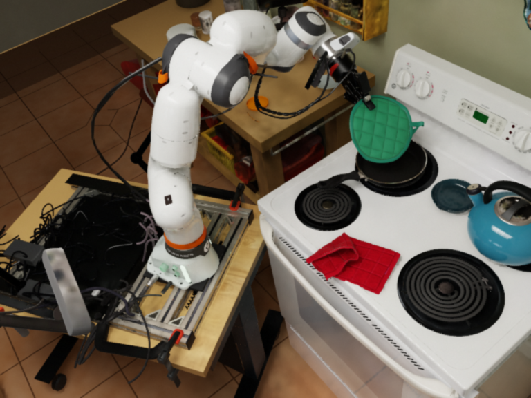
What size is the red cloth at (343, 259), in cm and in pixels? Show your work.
Actual span ≈ 18.9 cm
Edge pixels: (318, 250), (389, 276)
Span in the image = √((389 - 318)² + (276 - 250)²) = 76 px
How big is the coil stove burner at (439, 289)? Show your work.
Actual span ≈ 18.5 cm
Edge pixels: (406, 289), (486, 289)
Span in the image = 486 - 406 = 80 px
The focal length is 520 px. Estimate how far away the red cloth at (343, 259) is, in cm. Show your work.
Depth = focal length · actual span / span in the image = 520 · 18.9 / 76 = 129.3 cm
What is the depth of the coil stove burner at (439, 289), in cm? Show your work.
Depth = focal length · actual span / span in the image = 520 · 18.5 / 80 = 120.2 cm
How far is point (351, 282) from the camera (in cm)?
131.2
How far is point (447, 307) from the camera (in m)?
1.22
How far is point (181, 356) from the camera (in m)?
1.43
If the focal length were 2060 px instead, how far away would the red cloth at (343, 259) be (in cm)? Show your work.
Depth = focal length · actual span / span in the image = 2060 · 18.9 / 76 = 512.3 cm
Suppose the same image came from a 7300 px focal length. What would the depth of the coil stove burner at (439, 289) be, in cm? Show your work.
Depth = focal length · actual span / span in the image = 7300 · 18.5 / 80 = 1688.1 cm
